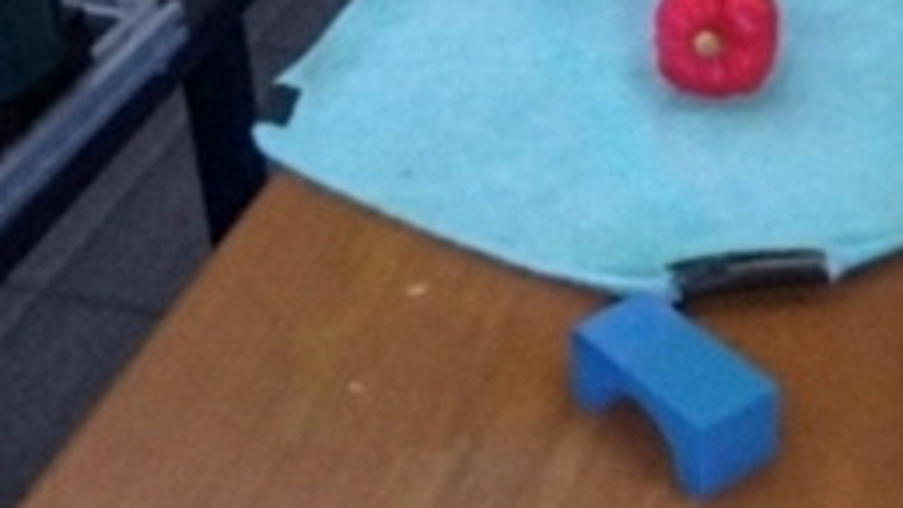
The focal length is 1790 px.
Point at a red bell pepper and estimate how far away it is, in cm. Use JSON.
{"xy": [691, 22], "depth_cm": 67.2}
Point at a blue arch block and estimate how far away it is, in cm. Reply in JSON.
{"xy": [670, 383], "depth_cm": 52.1}
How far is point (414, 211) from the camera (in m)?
0.649
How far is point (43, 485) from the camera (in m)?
0.553
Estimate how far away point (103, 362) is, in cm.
170.1
